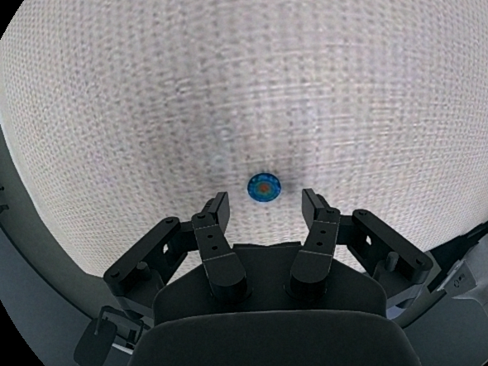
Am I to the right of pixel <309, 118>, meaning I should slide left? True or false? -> False.
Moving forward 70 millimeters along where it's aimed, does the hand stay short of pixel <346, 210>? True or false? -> False.
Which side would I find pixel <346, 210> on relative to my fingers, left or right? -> Right.
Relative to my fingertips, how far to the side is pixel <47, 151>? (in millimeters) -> Left by 263 millimeters.
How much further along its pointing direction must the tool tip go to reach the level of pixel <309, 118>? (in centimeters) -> 1 centimeter.
